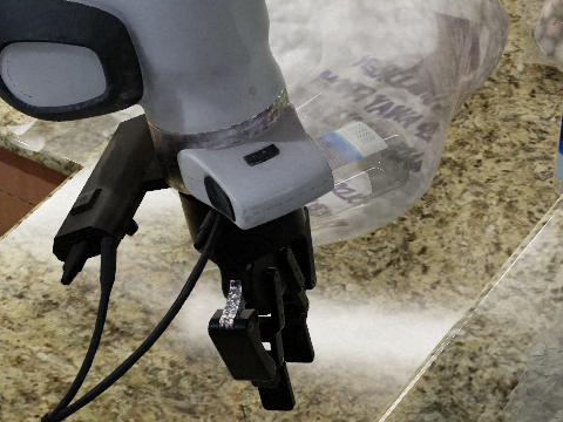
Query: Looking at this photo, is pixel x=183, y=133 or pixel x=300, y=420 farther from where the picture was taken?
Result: Pixel x=300, y=420.
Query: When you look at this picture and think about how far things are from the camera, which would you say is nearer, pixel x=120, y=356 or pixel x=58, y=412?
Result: Pixel x=58, y=412.
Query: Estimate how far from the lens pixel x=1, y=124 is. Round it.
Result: 6 ft.
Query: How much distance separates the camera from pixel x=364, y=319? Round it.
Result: 5 ft.
